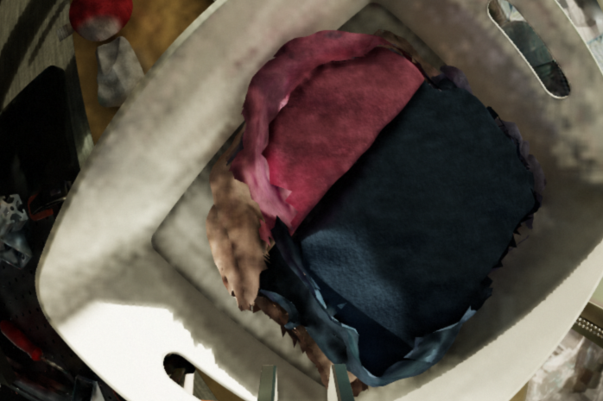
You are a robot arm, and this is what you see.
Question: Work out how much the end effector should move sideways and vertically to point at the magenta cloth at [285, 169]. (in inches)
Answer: Left by 0.3in, up by 4.0in.

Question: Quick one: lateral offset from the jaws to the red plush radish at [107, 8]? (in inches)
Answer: Left by 7.4in.

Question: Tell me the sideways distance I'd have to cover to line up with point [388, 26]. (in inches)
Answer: Right by 3.8in.

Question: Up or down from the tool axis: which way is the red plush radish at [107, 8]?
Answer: Up.

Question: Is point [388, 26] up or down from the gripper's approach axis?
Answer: Up.

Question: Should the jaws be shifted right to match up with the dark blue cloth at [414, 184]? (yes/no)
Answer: Yes.

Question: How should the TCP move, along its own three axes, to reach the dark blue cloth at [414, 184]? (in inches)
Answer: Right by 2.8in, up by 3.7in, forward by 2.2in.

